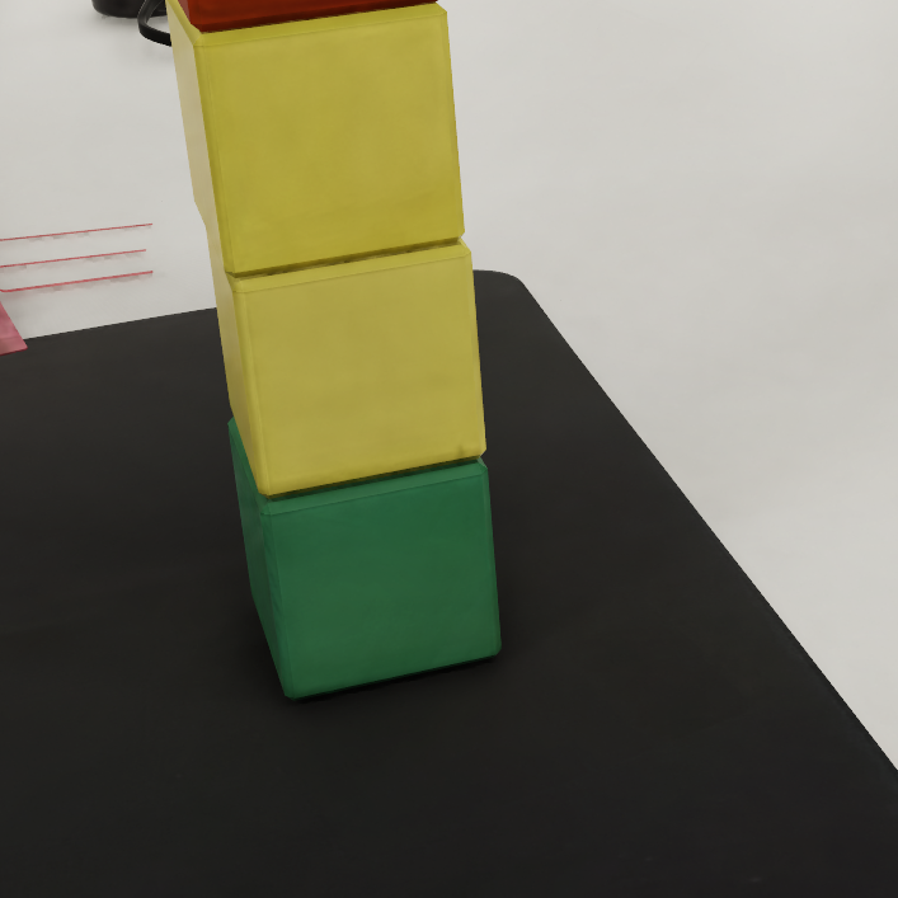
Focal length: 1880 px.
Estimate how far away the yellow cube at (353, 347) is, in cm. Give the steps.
Actual size: about 5.7 cm
Opposite edges: (224, 365), (477, 331)
Size in pixels = sqrt((477 - 224)^2 + (365 - 331)^2) = 255 px
Distance from the camera = focal length * actual size / size in pixels = 1880 * 5.7 / 255 = 42.0 cm
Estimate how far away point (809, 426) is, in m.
0.526
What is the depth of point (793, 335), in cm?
58.2
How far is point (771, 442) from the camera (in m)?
0.518
